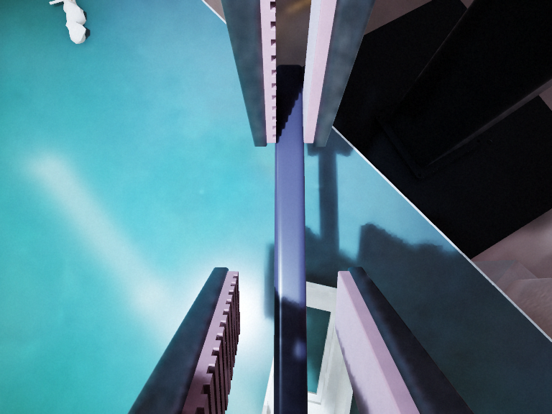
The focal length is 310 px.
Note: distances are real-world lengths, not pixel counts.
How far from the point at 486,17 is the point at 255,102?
45.2 cm

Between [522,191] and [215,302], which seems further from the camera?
[522,191]

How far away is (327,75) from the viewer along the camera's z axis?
0.251 feet

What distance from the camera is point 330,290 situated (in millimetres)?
187

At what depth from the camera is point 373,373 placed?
0.182ft

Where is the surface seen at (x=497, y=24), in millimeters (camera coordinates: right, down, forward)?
(271, -223, 377)

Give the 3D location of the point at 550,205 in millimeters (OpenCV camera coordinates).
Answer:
(595, -4, 667)

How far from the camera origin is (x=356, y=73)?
0.733 metres

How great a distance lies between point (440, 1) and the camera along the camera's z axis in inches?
30.49

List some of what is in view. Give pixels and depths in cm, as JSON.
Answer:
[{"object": "craft knife", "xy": [285, 175], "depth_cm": 10.1}]

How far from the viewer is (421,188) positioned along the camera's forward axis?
2.215 ft

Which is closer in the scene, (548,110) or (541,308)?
(541,308)

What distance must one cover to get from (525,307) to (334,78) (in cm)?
63.6

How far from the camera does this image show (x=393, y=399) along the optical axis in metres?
0.046

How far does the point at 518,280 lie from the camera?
1.981 feet

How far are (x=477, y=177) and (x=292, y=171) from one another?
73.0 centimetres

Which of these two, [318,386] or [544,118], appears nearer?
[318,386]

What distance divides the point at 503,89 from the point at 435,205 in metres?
0.303
